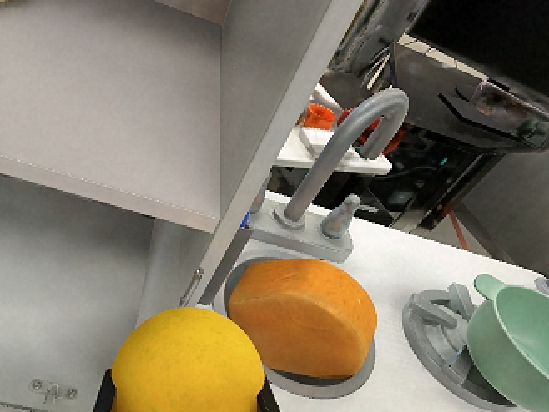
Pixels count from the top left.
Say which is more distant from the camera: the yellow ball at (186, 394) or the tap knob at (344, 212).
Answer:
the tap knob
Identify whichever of the orange sponge at (299, 317) and the tap spout at (392, 115) lies farther from the camera.
Answer:
the tap spout
For this image, determine the depth of point (251, 256). In mm, please.
Answer:
430 millimetres
Need to know if point (57, 366) is further from the camera than point (40, 236). Reply YES or NO.
Answer:
NO
Guess how far point (45, 296) is from the lens. In mm, please.
Answer:
378 millimetres
What is the distance between the yellow ball at (186, 394) and point (2, 14), measured point to point, in mm?
Answer:
265 millimetres
Judging by depth only, is point (0, 341) nearer to the viewer than point (19, 64)? Reply YES or NO.
Answer:
NO
